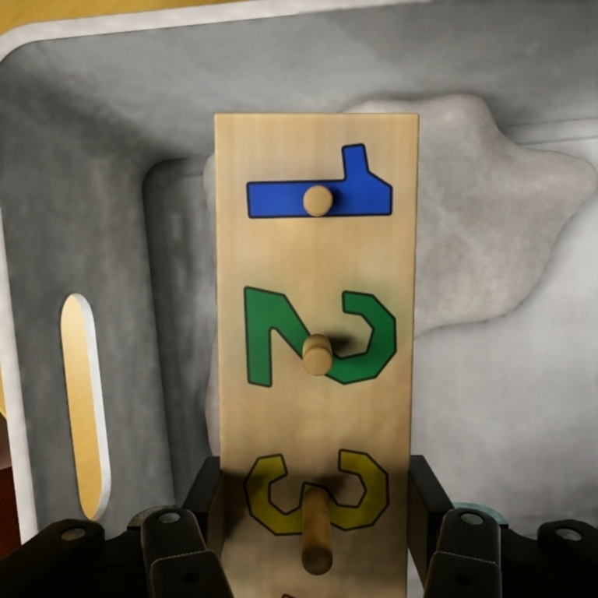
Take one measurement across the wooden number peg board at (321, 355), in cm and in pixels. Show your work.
Physical size ~ 5.3 cm
Edge pixels: (218, 355), (413, 355)
Size in the image = 413 - 218 = 195 px
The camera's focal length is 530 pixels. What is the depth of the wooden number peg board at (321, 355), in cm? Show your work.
Distance from the camera = focal length * physical size / size in the image = 530 * 5.3 / 195 = 14.4 cm
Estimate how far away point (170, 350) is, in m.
0.344
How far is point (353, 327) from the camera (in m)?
0.143
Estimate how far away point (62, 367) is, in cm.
22.0
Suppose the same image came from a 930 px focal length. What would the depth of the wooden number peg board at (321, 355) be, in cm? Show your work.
Distance from the camera = focal length * physical size / size in the image = 930 * 5.3 / 195 = 25.3 cm
